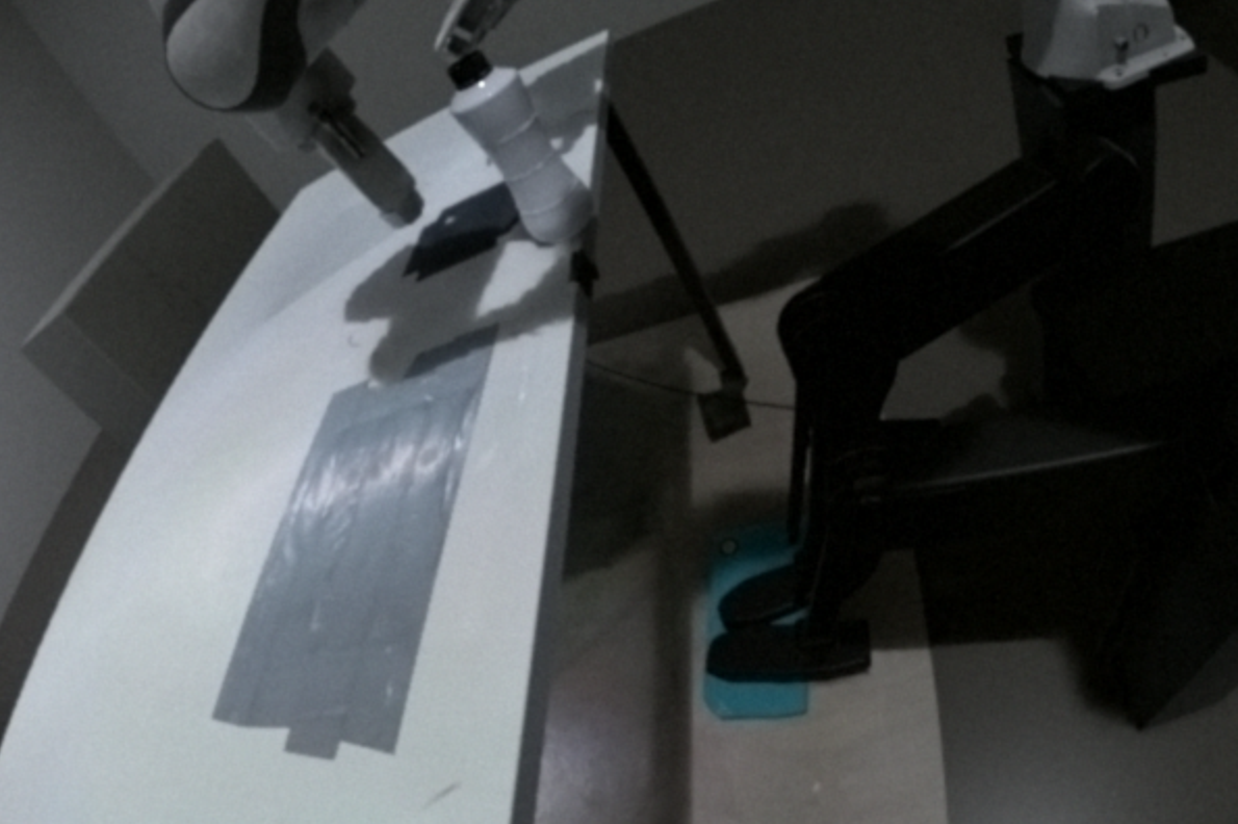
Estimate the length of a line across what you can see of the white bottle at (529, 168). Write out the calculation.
Physical size ≈ 18.2 cm
Edge pixels: (461, 56), (570, 235)
Apparent size = √((570 − 461)² + (235 − 56)²) = 210 px
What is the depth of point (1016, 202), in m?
0.591
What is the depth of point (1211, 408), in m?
0.388
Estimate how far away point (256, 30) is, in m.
0.322
